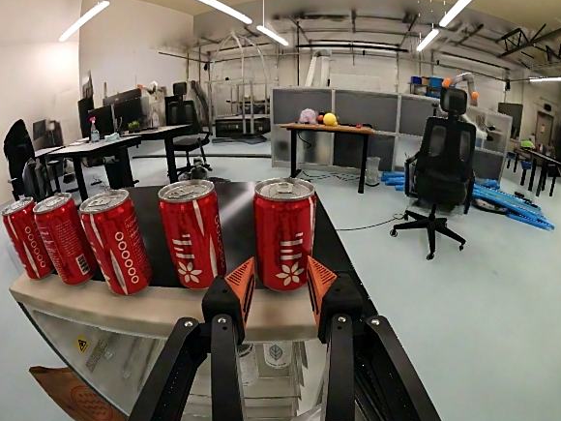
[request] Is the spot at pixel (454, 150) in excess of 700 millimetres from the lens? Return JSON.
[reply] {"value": true}
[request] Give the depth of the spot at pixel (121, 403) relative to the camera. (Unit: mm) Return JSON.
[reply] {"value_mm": 340}
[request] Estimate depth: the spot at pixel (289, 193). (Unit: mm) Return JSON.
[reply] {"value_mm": 211}
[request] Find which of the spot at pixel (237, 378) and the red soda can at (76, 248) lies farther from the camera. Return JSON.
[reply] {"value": "red soda can at (76, 248)"}
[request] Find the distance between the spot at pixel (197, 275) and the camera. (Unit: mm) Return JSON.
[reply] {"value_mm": 222}
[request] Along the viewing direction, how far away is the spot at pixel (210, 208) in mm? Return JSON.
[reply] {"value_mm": 209}
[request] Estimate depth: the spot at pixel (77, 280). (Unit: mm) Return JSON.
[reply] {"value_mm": 212}
